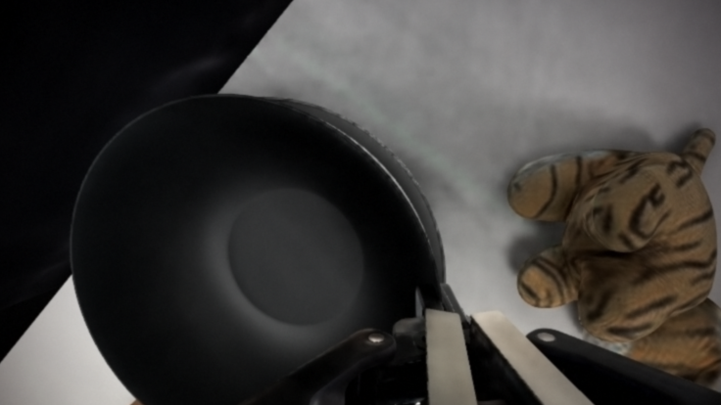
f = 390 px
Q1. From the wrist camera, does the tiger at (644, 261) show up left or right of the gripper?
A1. right

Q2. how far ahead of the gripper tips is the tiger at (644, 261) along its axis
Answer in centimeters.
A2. about 0.5 cm

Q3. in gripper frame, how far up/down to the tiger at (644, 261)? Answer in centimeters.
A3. up 1.9 cm

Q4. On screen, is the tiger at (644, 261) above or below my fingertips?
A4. above

